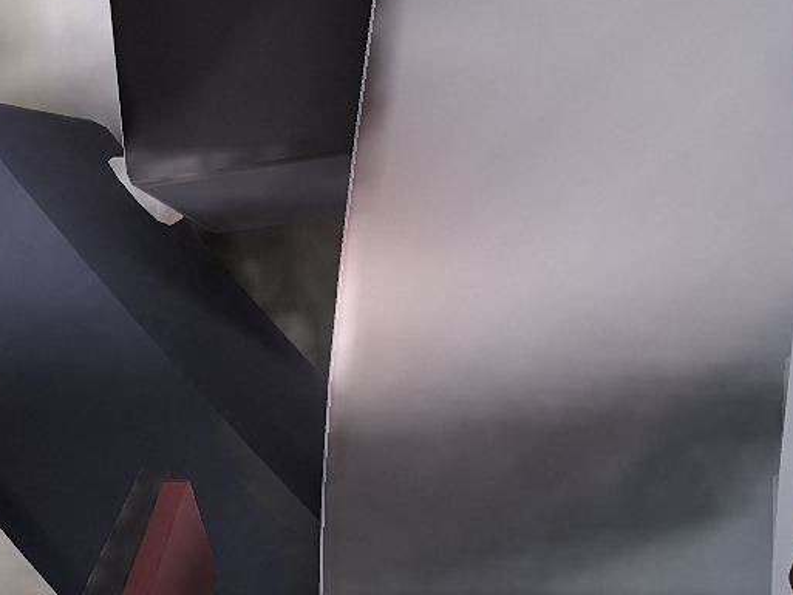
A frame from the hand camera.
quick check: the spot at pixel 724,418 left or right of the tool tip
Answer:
right
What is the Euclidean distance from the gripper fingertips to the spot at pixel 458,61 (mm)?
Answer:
72 millimetres away.
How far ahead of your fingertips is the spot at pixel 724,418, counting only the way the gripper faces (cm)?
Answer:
2.3 centimetres more.
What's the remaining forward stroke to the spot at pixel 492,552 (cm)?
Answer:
1.0 centimetres along the approach axis.
